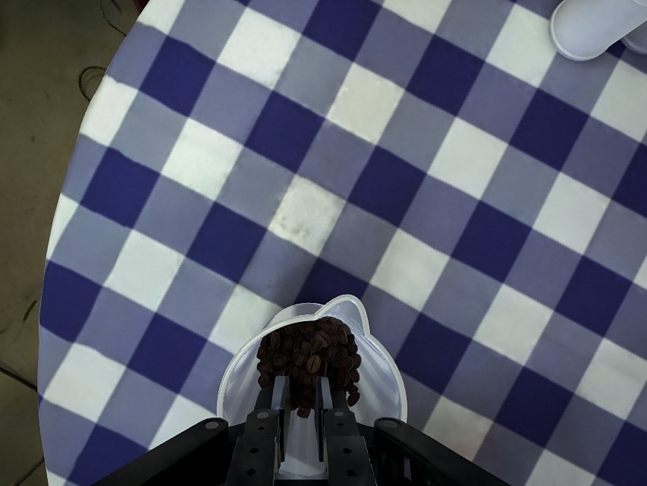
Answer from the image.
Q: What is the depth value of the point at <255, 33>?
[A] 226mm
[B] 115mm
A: [A] 226mm
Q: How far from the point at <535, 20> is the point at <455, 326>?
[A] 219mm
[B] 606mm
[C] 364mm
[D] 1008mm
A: [A] 219mm
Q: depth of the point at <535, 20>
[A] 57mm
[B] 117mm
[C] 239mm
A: [C] 239mm
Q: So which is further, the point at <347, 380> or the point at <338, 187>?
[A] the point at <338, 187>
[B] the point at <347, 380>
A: [A] the point at <338, 187>
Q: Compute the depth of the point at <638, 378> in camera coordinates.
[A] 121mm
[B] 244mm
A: [B] 244mm
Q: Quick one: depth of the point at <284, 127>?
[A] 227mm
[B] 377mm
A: [A] 227mm
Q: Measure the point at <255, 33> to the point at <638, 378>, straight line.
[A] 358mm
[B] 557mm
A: [A] 358mm
